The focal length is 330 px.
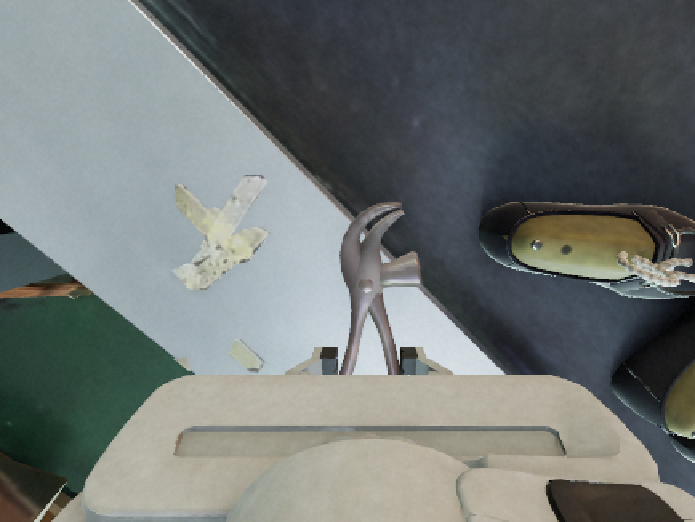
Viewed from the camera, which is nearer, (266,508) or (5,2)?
(266,508)

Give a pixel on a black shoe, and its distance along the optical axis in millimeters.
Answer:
[610, 252], 236 millimeters

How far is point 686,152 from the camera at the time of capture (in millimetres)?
295

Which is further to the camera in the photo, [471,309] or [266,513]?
[471,309]

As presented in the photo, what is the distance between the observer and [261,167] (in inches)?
11.54

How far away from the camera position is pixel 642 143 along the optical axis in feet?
0.974

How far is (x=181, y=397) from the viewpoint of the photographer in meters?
0.150

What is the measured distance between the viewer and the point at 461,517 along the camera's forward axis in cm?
6.8

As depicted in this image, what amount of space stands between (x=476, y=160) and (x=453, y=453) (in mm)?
270

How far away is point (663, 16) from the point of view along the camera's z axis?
276 millimetres

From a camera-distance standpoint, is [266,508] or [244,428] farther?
[244,428]

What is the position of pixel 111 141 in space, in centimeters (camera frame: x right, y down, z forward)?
(-19.2, -9.7, 29.9)

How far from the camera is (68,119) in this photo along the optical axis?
0.976ft

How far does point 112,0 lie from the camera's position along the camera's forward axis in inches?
10.86

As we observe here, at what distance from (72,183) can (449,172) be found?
0.332 meters

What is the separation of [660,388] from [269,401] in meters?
0.374

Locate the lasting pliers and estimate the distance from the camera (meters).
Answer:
(365, 274), 0.192 meters

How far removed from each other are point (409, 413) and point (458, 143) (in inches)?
10.22

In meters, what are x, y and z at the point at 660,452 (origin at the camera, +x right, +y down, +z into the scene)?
(0.379, 0.232, 0.364)
